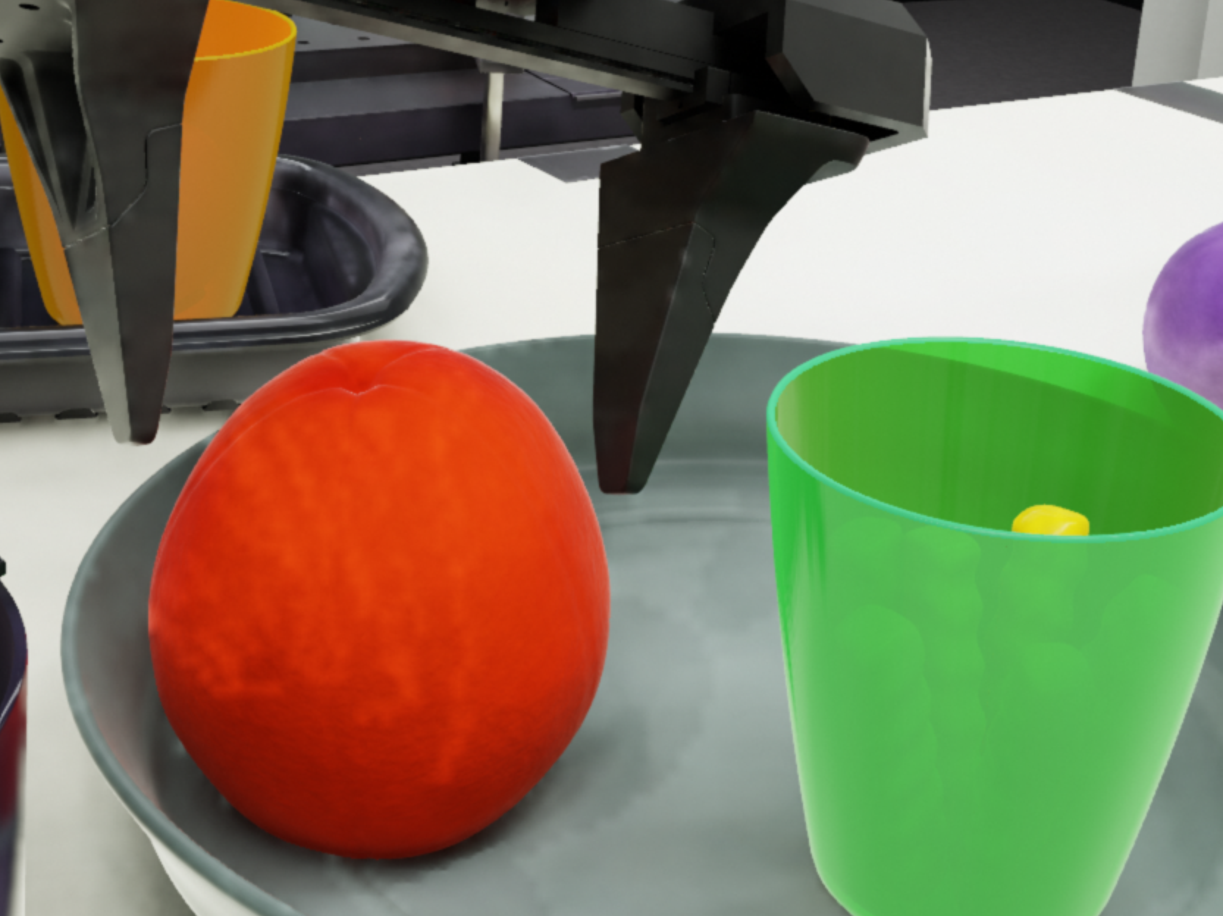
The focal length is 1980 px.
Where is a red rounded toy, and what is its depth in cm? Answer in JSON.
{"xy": [376, 576], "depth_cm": 29.8}
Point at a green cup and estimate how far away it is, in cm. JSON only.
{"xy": [1031, 671], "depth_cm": 28.5}
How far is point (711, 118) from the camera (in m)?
0.38
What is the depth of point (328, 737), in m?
0.30
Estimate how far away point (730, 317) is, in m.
0.60
